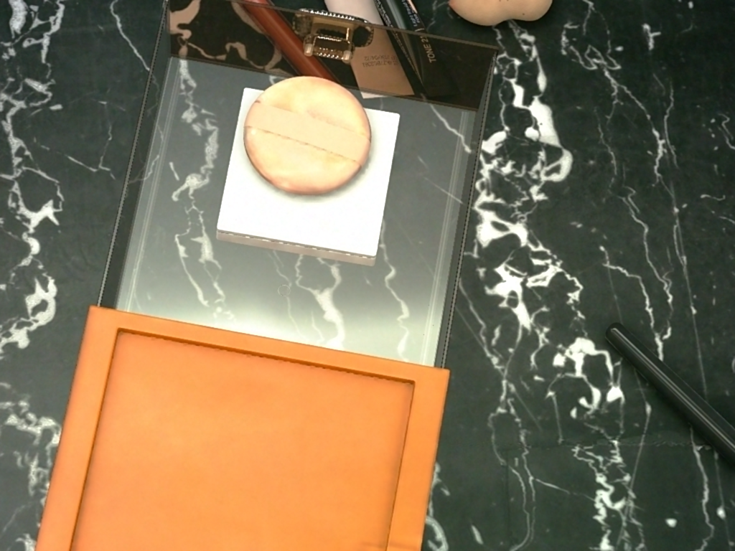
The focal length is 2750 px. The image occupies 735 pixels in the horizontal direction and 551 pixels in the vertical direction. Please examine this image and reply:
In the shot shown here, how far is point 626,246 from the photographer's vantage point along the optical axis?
1.488 meters

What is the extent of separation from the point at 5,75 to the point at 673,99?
1.209 ft

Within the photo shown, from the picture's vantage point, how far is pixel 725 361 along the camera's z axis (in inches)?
57.70

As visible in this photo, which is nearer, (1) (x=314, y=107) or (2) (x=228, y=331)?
(2) (x=228, y=331)

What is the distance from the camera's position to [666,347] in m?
1.466

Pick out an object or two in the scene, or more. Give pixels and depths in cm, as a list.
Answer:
- round powder puff [295,151]: 129.9 cm
- black makeup brush [654,374]: 144.7 cm

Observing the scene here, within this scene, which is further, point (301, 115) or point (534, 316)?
point (534, 316)

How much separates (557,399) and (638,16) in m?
0.237

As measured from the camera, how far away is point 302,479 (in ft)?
3.912

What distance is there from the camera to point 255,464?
1.193 metres

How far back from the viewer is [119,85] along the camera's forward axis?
150.5 centimetres

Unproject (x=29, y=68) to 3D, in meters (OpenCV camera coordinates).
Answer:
(-0.185, -0.113, 1.505)

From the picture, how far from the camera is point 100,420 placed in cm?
119.7

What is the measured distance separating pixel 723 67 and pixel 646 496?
25.8 centimetres

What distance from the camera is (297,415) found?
3.949 ft

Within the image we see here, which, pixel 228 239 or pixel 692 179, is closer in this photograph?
pixel 228 239

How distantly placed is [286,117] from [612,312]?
0.257 m

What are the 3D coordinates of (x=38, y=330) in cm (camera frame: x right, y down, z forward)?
(-17.3, 2.9, 144.5)
